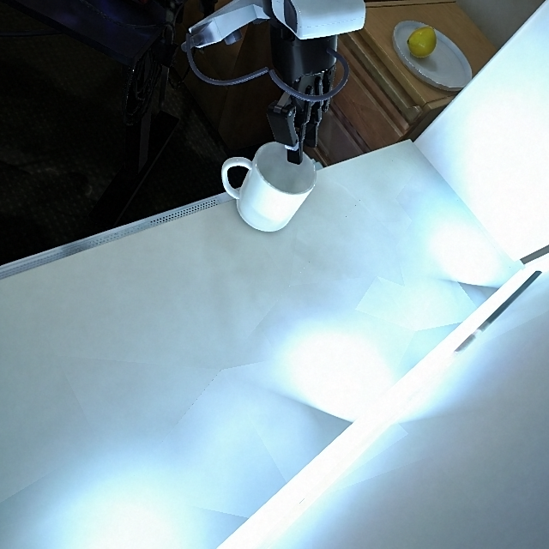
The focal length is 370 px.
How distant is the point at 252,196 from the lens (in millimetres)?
522

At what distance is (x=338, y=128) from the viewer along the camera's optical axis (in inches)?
48.09

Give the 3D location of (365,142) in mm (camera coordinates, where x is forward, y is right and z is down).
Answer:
(1168, 286, -413)

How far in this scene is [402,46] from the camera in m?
1.05

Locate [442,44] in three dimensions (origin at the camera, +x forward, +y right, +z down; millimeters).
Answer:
(1134, 510, -701)

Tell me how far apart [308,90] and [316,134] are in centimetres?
8.8

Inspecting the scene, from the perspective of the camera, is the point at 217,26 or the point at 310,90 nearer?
the point at 217,26

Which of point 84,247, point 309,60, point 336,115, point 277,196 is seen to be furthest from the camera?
point 336,115

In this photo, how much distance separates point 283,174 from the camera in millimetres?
580

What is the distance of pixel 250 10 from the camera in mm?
403

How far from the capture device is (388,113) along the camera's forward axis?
3.518 ft

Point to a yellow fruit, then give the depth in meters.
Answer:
(418,46), 1.010 meters

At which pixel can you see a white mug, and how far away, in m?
(271, 171), 0.580 m

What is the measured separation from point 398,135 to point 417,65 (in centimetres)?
19.3

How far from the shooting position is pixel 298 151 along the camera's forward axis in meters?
0.51

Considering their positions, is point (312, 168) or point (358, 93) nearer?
point (312, 168)

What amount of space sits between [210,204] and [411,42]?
2.434ft

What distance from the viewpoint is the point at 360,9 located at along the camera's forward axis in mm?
333

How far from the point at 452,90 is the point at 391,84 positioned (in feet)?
0.57
